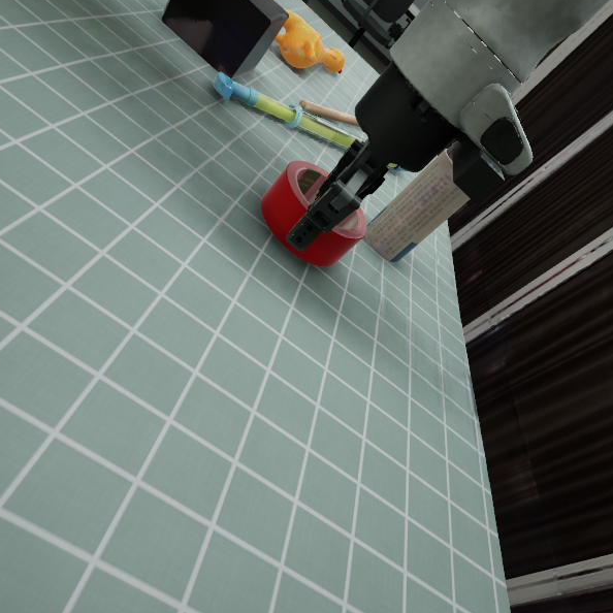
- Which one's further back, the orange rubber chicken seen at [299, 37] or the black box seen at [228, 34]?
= orange rubber chicken
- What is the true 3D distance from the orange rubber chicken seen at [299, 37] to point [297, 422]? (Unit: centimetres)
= 69.7
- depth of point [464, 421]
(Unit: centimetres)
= 46.8
